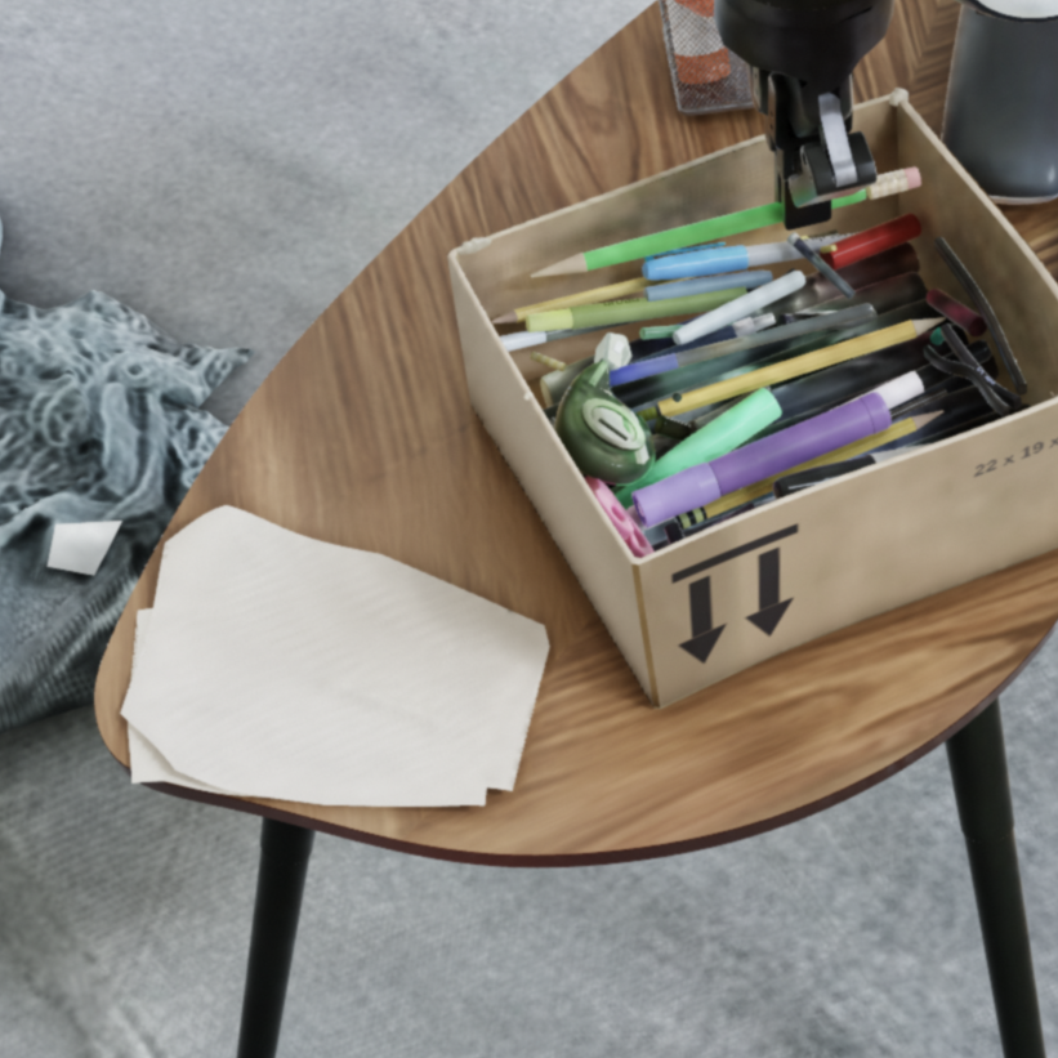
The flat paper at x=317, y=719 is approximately 0.6 feet in width.
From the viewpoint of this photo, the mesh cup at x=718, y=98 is 5.7 feet away.
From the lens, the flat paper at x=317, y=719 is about 4.9 feet away.
